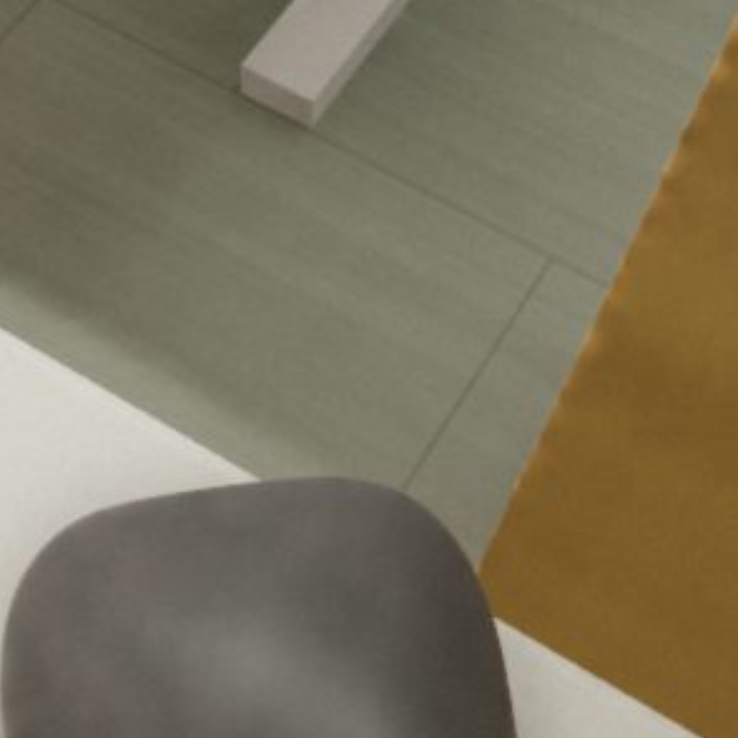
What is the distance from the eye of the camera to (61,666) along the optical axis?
15.7cm

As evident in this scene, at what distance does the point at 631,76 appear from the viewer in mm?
1218

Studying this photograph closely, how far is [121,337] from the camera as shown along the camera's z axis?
3.439 feet

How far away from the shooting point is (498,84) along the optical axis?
1201mm

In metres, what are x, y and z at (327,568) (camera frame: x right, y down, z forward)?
(-0.005, 0.024, 0.164)

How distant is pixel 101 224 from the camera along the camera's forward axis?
3.597ft

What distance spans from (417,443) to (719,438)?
29.46 inches

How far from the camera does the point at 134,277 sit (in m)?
1.075

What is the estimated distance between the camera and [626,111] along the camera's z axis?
119.9cm

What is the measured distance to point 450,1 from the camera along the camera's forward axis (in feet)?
4.074

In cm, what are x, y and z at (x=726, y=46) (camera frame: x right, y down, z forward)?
(5.2, -4.7, 20.8)

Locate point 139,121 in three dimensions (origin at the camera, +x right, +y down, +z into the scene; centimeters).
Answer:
(-19.2, -20.5, 114.9)

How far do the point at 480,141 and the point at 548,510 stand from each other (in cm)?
85.7

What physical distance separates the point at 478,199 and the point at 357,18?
18.7 cm

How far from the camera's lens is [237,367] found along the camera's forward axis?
1.045m
